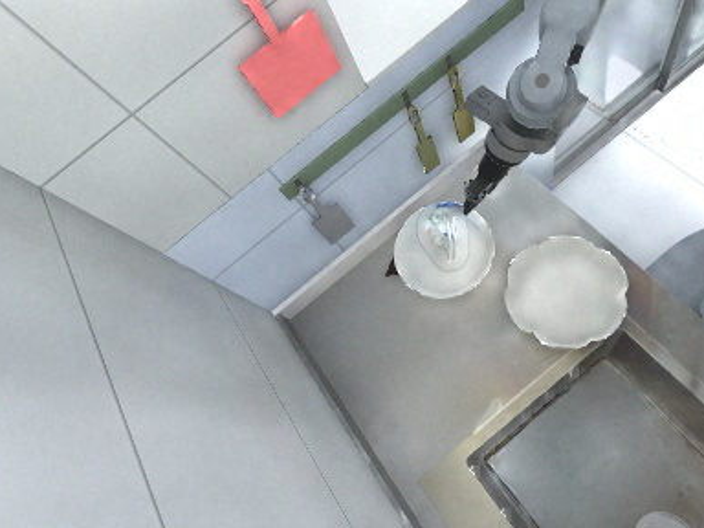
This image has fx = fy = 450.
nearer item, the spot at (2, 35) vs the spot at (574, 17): The spot at (2, 35)
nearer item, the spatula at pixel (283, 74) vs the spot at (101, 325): The spot at (101, 325)
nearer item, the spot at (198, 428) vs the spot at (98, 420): The spot at (98, 420)
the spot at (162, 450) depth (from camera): 39cm
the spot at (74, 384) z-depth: 36cm
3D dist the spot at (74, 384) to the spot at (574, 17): 65cm
